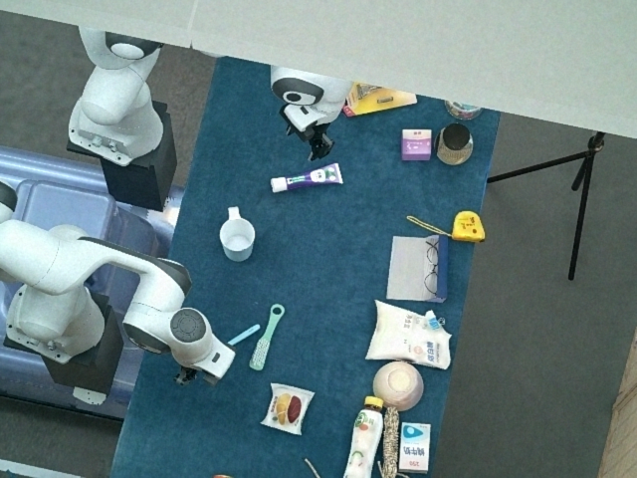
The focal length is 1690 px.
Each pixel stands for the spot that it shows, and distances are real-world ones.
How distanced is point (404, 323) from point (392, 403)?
18.9 centimetres

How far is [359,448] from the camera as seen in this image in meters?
3.775

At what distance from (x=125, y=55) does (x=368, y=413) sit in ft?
3.264

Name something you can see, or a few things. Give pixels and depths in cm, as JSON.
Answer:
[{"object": "yellow tape measure", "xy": [471, 232], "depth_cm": 396.9}, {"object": "purple toothpaste tube", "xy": [331, 174], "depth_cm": 402.8}, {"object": "white bottle", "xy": [371, 428], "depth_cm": 378.5}, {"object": "white bag", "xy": [390, 336], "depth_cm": 387.9}]

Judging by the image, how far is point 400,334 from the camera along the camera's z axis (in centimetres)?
387.7

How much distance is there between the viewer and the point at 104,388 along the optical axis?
413.3 cm

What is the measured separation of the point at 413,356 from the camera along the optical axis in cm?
386.6

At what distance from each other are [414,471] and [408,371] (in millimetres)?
224

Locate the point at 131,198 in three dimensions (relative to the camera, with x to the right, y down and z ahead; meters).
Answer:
(-0.476, -0.103, 4.317)

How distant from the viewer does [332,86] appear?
3.602 meters

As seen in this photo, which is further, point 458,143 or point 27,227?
point 458,143

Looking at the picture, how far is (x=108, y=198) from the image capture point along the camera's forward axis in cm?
398.7

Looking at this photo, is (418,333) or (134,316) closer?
(134,316)

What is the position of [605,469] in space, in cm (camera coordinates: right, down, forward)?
(76.0, 61.0, 447.8)

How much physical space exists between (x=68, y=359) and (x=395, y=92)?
3.345 ft

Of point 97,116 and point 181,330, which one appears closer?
point 181,330

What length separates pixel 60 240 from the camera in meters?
3.274

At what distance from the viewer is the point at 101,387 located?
413.1cm
